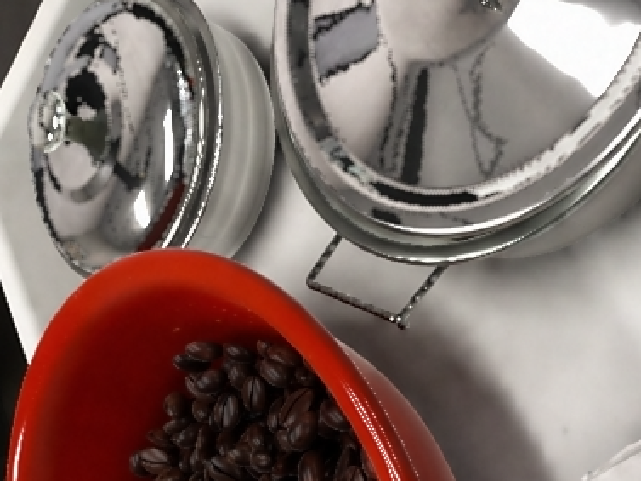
Input: How far does the knobbed steel lid at (x=141, y=96) lie from the point of view of this shot (inches)? A rough figure will do. Return JSON.
Output: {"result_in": 8}
Input: How far does the steel lidded pot at (x=556, y=230) lie from the point of view of this shot (inches)? A rough figure will do. Return JSON.
Output: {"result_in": 4}
Input: How far does point (x=441, y=174) lie from the point of view of this shot (inches)? A rough figure will do. Return JSON.
Output: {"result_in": 5}
Input: How far does point (x=291, y=435) lie from the point of view of this shot (inches)? A rough figure will do. Return JSON.
Output: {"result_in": 6}
Input: How far does point (x=436, y=82) lie from the point of view of this shot (inches)? A rough figure will do. Return JSON.
Output: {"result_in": 5}
